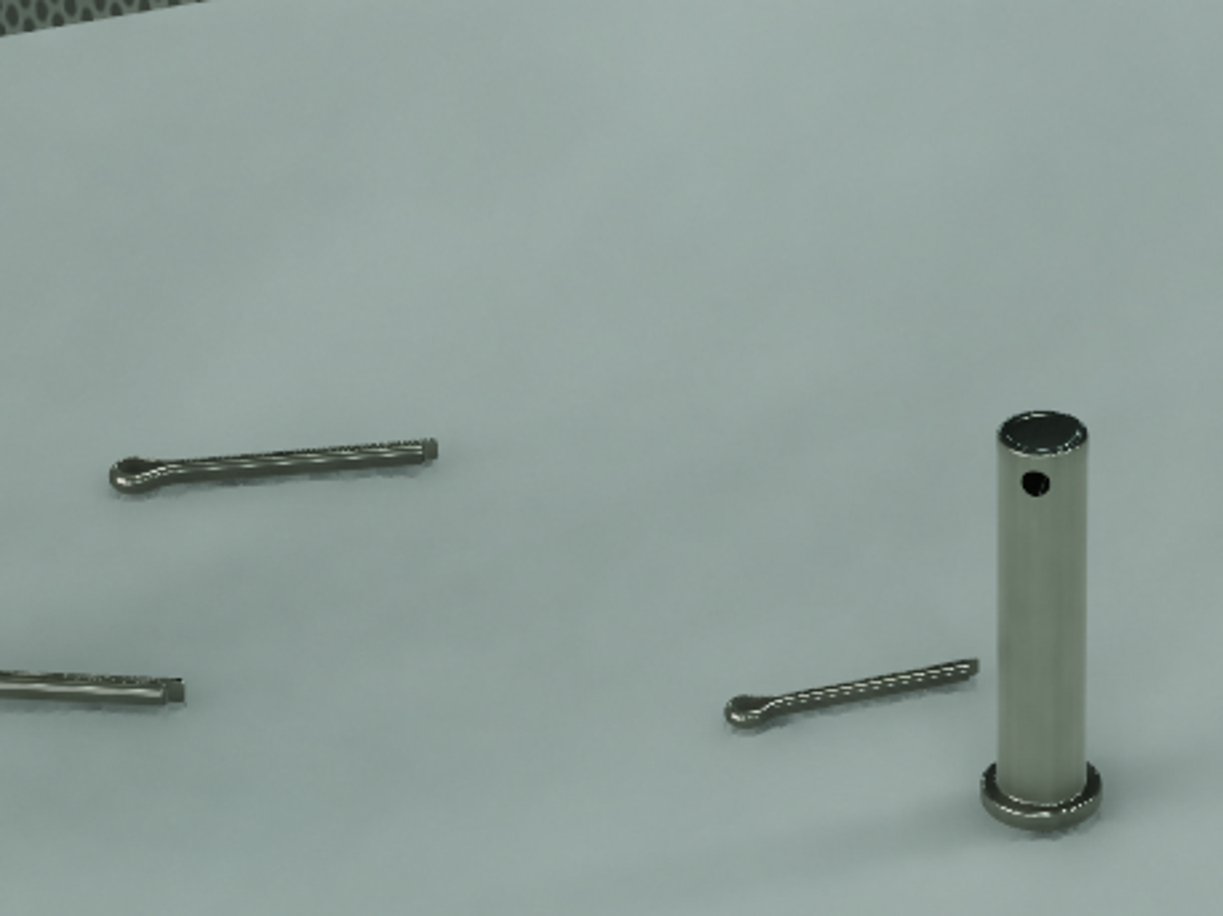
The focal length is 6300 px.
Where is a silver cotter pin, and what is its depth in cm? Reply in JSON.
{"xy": [124, 684], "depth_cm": 97.0}
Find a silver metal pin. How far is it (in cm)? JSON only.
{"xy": [1032, 767], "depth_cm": 93.8}
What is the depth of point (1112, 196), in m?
1.114
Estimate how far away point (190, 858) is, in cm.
93.8
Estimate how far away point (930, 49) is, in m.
1.163
